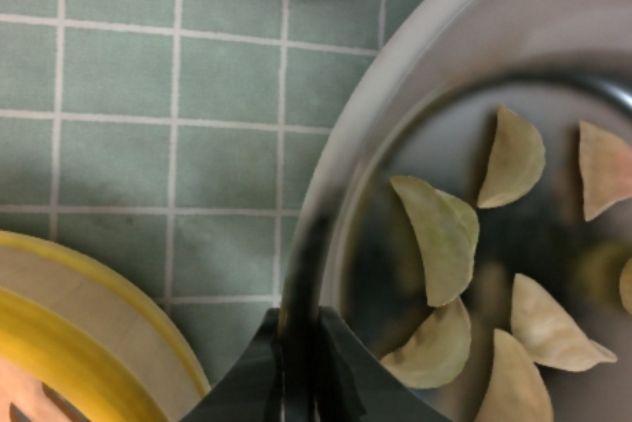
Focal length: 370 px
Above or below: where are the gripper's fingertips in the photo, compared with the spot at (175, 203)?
In the photo, the gripper's fingertips are below the spot at (175, 203).
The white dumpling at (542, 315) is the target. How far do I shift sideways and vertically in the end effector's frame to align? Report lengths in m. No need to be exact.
The alignment correction needed for the white dumpling at (542, 315) in the gripper's frame is 0.11 meters to the right and 0.02 meters down.
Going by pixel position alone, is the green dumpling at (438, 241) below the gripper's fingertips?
No.
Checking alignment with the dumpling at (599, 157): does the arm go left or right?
Relative to the gripper, the dumpling at (599, 157) is on the right.
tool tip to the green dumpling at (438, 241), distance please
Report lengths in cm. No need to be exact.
Measured at the fingertips, my distance to the green dumpling at (438, 241) is 7 centimeters.
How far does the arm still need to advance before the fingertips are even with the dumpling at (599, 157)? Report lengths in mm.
Only counting the approach direction, the dumpling at (599, 157) is forward of the fingertip plane by 74 millimeters.
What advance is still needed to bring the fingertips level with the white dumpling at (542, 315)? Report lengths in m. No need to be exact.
The forward offset of the white dumpling at (542, 315) from the gripper's fingertips along the gripper's axis is 0.04 meters.
